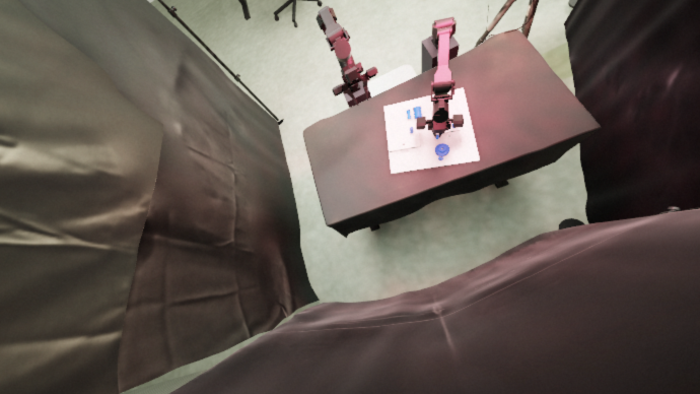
Operator: how about point (433,372), is it farther than 40 inches from the camera
Robot: No
Operator: Identify whichever of point (148,157) and the light stand at (503,10) lies farther from the camera.
Robot: light stand at (503,10)
Operator: Which is closer: point (422,54), point (60,76)?
Robot: point (60,76)
Operator: How much farther off is point (429,34) than point (97,83) (inches)? Just the number.
Robot: 51.9
